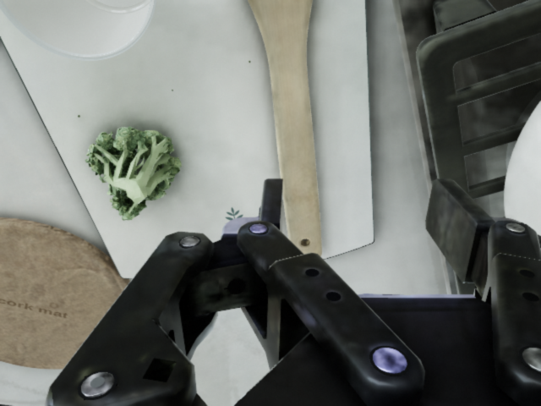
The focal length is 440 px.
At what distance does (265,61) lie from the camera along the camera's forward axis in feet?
0.89

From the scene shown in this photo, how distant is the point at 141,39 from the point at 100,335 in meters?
0.22

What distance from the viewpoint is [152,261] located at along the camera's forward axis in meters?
0.11

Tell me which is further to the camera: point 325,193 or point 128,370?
point 325,193

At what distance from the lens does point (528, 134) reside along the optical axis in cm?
22.7

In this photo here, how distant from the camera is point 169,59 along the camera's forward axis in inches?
10.58

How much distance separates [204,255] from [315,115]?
7.83 inches

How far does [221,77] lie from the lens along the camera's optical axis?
27.6 centimetres

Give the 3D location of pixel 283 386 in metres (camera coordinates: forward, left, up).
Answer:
(0.078, -0.002, -0.032)

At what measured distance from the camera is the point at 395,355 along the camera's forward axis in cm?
7.3

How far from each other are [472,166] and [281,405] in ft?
1.04

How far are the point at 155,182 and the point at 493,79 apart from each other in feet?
0.70

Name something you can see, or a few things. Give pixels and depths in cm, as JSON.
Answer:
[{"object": "broccoli floret", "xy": [133, 186], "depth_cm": 28.2}, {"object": "wooden spatula", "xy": [290, 79], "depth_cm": 27.1}, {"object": "hob grate", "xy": [468, 33], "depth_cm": 22.8}]

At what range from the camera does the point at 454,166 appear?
275mm

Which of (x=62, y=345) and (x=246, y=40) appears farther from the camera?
(x=62, y=345)

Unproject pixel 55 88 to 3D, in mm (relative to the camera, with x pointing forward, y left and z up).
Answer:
(277, 134, 72)

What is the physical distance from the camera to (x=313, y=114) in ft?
0.96

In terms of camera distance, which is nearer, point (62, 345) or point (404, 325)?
point (404, 325)
